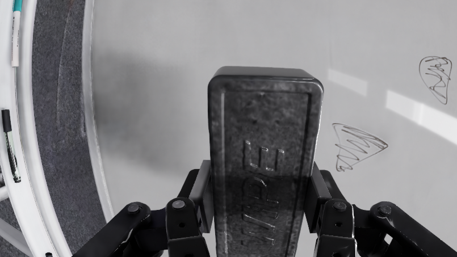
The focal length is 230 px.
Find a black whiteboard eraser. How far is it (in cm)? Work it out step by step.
Pixel: (268, 213)
Edge pixels: (210, 166), (312, 169)
Size in pixels = sqrt((312 - 210)^2 + (169 - 166)^2) = 102 px
Actual size: about 4.8 cm
Depth = focal length * actual size / size in pixels = 230 * 4.8 / 102 = 10.8 cm
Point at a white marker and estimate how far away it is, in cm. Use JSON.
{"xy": [15, 41], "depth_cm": 25.6}
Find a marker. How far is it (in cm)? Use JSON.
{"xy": [16, 175], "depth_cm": 24.8}
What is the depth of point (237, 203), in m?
0.111
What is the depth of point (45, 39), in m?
0.928
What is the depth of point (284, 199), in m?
0.112
